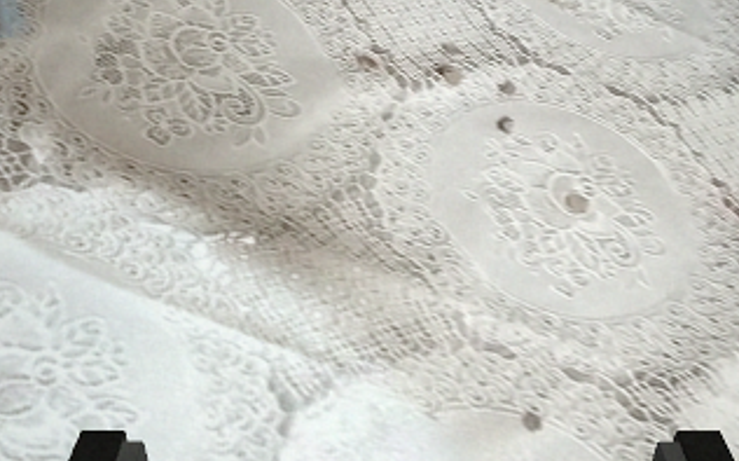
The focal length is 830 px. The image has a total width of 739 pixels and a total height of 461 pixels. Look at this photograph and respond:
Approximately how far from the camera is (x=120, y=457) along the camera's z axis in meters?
0.12

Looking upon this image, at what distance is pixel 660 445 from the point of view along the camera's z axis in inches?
4.80

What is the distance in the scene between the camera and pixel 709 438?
12.2cm

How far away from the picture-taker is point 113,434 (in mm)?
123
